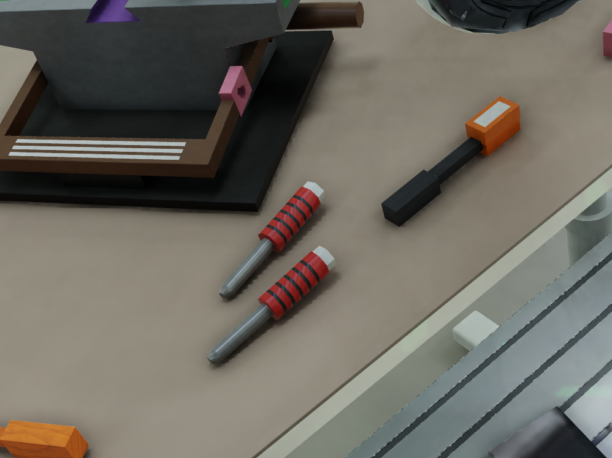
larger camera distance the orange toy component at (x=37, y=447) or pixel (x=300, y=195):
Pixel (x=300, y=195).
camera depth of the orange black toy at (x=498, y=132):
0.607 m.
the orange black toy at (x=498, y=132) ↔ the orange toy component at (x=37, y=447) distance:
0.305 m.
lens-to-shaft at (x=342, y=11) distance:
0.666 m.
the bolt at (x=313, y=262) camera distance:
0.557 m.
